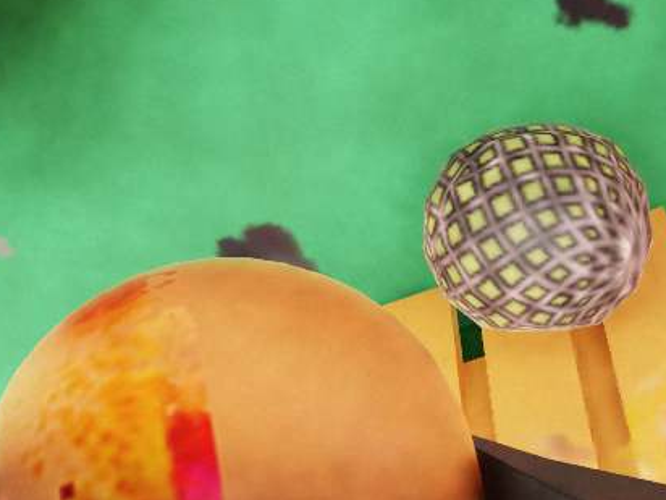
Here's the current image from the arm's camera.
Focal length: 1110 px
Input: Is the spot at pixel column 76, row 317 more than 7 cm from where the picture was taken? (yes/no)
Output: Yes
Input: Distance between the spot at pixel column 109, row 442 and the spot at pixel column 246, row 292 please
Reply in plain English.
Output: approx 2.8 cm
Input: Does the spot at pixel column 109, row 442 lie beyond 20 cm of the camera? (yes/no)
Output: No
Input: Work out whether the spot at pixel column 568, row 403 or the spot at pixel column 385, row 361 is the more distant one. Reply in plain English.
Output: That's the spot at pixel column 568, row 403.
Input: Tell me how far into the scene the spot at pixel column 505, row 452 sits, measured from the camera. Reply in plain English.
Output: Somewhere near 15.1 cm.
